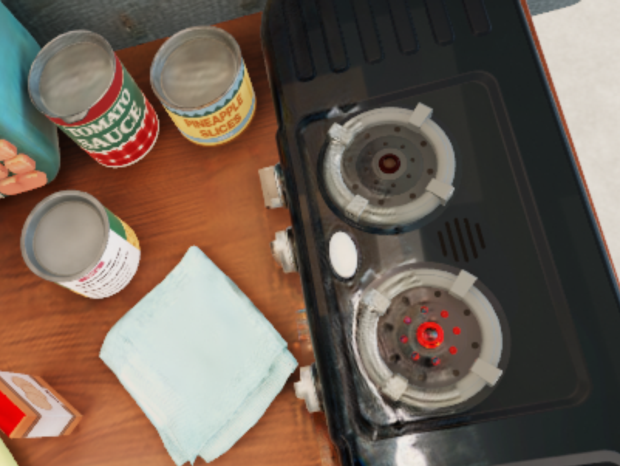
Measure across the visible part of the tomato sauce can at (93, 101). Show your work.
Physical span: about 6.1 cm
Endpoints: (64, 131), (125, 69)
Span in the image = sqrt((125 - 64)^2 + (131 - 69)^2) = 87 px
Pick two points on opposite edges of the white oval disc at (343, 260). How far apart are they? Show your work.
Physical span: about 2.9 cm
Endpoints: (343, 232), (343, 277)
Span in the image = 277 - 232 = 45 px
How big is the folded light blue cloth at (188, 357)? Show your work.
Physical span: about 12.2 cm
Endpoints: (136, 305), (255, 424)
Span in the image = sqrt((255 - 136)^2 + (424 - 305)^2) = 168 px
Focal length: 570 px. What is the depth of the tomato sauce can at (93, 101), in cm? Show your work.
Depth = focal length * physical span / span in the image = 570 * 6.1 / 87 = 40.0 cm
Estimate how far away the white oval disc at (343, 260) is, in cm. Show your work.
Depth = focal length * physical span / span in the image = 570 * 2.9 / 45 = 36.7 cm
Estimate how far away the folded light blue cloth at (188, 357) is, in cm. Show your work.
Depth = focal length * physical span / span in the image = 570 * 12.2 / 168 = 41.4 cm
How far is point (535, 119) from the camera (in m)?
0.351
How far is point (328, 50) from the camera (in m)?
0.390
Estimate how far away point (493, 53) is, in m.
0.367
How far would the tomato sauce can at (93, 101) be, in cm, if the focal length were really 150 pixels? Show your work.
Depth = focal length * physical span / span in the image = 150 * 6.1 / 87 = 10.5 cm
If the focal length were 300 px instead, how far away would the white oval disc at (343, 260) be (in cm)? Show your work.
Depth = focal length * physical span / span in the image = 300 * 2.9 / 45 = 19.3 cm
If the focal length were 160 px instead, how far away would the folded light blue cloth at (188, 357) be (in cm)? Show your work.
Depth = focal length * physical span / span in the image = 160 * 12.2 / 168 = 11.6 cm
